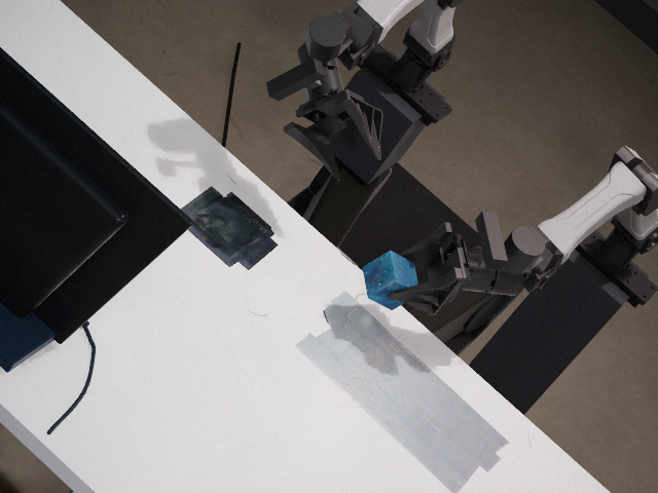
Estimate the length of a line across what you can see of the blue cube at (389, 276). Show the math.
Actual span ≈ 8.0 cm
Opposite edges: (376, 302), (400, 256)
Apparent span = √((400 - 376)² + (302 - 256)²) = 52 px
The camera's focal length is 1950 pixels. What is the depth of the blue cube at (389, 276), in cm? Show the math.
Distance = focal length · actual span / apparent span = 1950 · 8.0 / 52 = 300.0 cm
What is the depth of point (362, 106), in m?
3.019
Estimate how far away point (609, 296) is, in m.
3.483
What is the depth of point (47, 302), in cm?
266.6
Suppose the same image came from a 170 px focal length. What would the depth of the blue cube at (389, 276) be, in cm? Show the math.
Distance = focal length · actual span / apparent span = 170 · 8.0 / 52 = 26.2 cm
